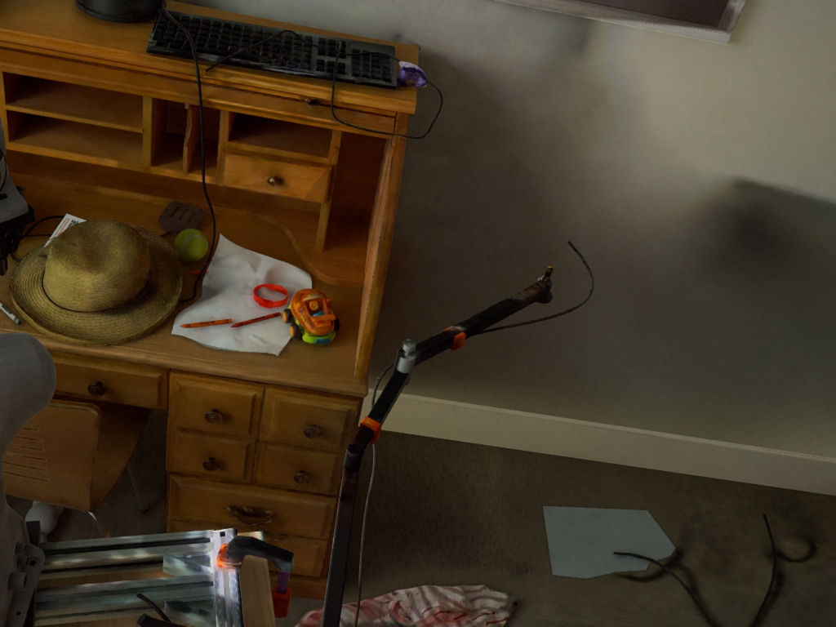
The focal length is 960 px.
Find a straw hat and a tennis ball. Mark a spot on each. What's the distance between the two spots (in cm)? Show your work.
Straw hat: pixel (46, 278), depth ≈ 173.4 cm
Tennis ball: pixel (186, 246), depth ≈ 188.7 cm
Gap in the image plane ≈ 22.8 cm
Depth gap = 188.7 - 173.4 = 15.3 cm
Total distance = √(gap in the image plane² + depth gap²) = √(22.8² + 15.3²) = 27.5 cm
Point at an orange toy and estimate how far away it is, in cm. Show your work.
Location: (313, 328)
Edges: (290, 304), (335, 333)
Span in the image = √((335 - 290)² + (333 - 304)²) = 54 px
True span ≈ 10.2 cm
Depth = focal length · true span / span in the image = 960 · 10.2 / 54 = 181.3 cm
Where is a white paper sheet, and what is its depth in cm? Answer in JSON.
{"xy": [233, 300], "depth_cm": 186.3}
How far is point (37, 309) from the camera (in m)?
1.73
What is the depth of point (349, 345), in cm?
183.6
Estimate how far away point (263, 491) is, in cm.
197.8
